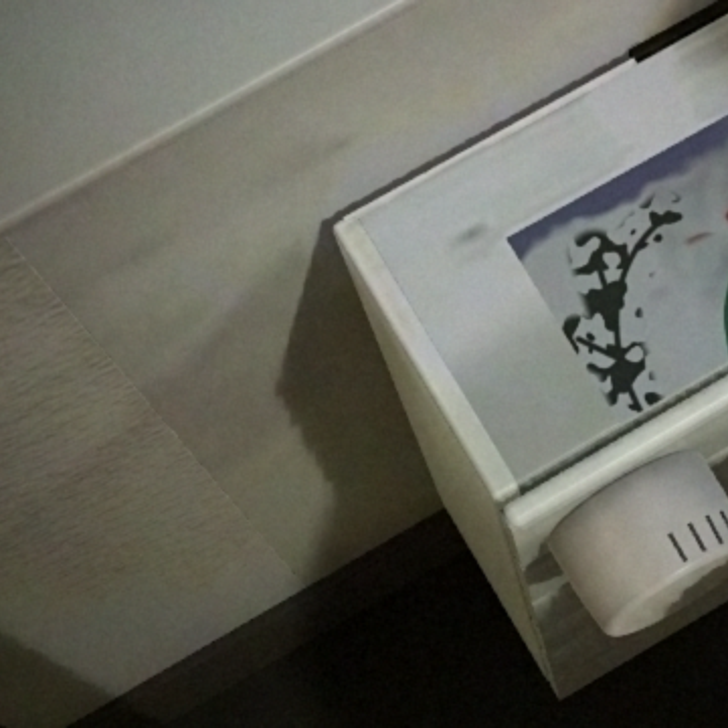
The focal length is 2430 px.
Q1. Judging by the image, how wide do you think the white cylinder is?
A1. 61 mm

